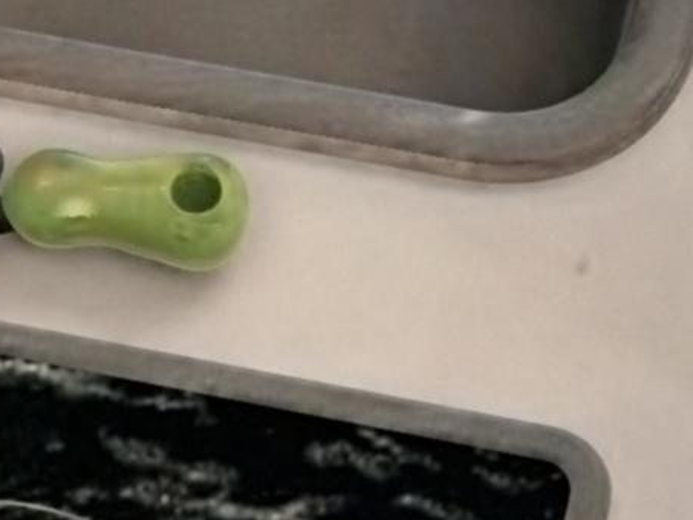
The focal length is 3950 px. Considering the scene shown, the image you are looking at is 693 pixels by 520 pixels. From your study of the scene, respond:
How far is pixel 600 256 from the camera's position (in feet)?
2.502

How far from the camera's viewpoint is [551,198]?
0.769m

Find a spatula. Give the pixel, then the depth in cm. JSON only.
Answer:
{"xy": [165, 202], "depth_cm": 74.4}

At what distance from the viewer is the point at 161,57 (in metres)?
0.779

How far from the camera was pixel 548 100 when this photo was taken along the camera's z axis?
2.796 feet

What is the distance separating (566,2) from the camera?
0.864 m

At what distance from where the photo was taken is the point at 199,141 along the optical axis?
0.776 m

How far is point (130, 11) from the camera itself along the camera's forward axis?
864 millimetres

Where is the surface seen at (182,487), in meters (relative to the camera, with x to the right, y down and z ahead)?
(-0.030, 0.042, 0.736)

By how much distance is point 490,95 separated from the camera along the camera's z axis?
2.799 ft

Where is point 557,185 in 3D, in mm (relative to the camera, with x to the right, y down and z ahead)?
(41, -14, 770)
